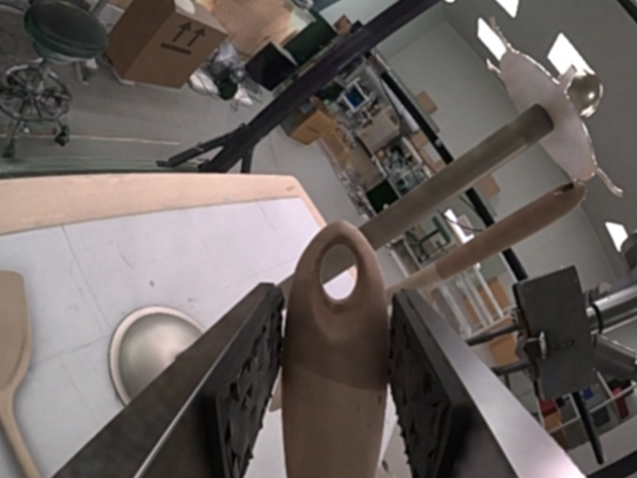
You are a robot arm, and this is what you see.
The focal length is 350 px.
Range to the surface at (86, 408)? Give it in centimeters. About 23.3 cm from the camera.
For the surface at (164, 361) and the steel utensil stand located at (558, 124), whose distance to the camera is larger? That's the surface at (164, 361).
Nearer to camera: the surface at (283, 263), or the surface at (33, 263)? The surface at (33, 263) sits closer.
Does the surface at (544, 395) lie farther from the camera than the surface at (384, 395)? Yep.
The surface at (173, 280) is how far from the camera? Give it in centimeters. It's 40.3 cm away.
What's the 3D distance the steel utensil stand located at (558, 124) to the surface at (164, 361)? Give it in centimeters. They're about 37.0 cm apart.
